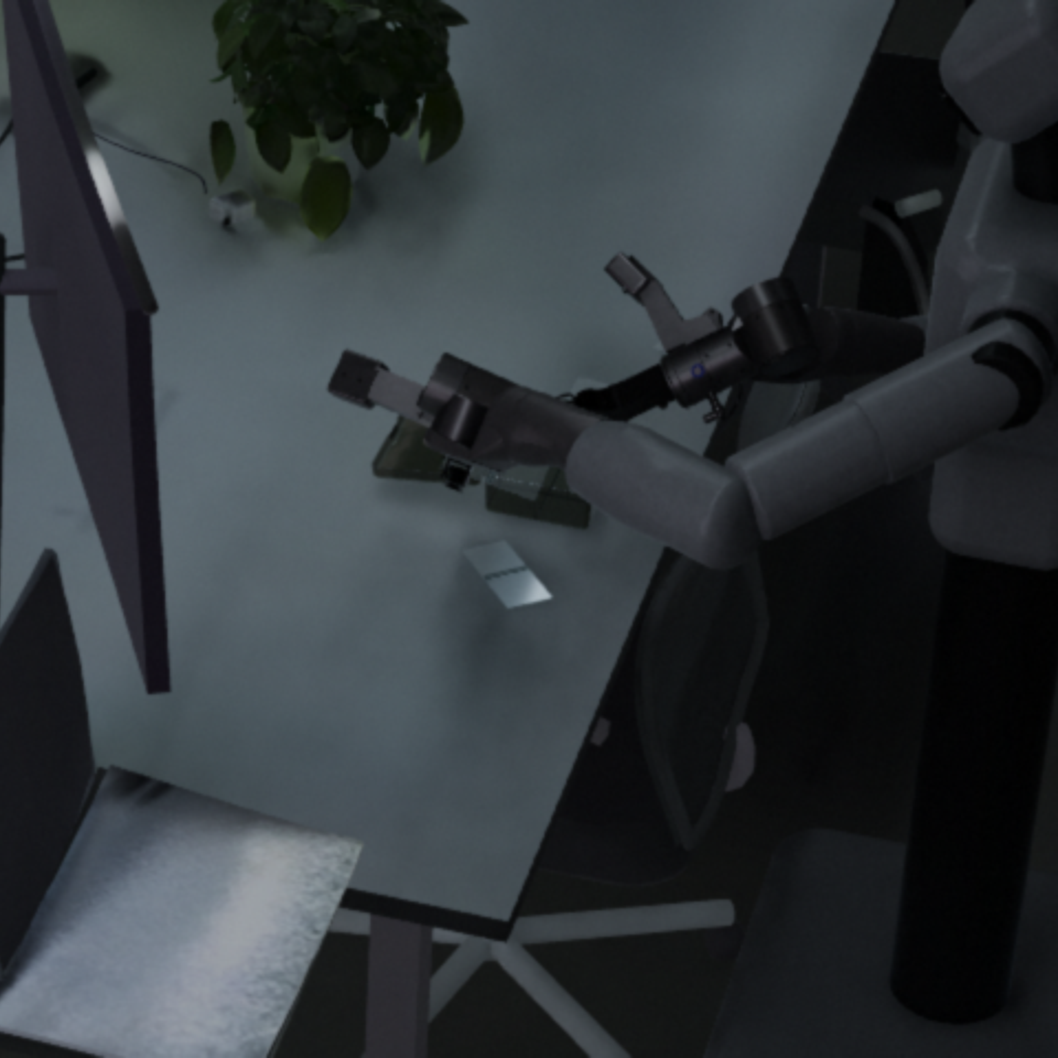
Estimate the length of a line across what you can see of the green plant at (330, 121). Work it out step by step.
Physical size ≈ 25.7 cm
Endpoints: (245, 121), (462, 121)
Size in the image = 462 − 245 = 217 px
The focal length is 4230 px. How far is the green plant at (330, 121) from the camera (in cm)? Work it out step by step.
Depth = focal length × physical size ÷ size in the image = 4230 × 25.7 ÷ 217 = 501.0 cm
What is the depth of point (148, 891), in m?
3.667
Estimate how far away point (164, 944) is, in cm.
361.0
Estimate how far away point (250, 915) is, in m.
3.654
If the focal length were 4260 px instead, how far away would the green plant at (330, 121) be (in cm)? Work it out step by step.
Depth = focal length × physical size ÷ size in the image = 4260 × 25.7 ÷ 217 = 504.5 cm
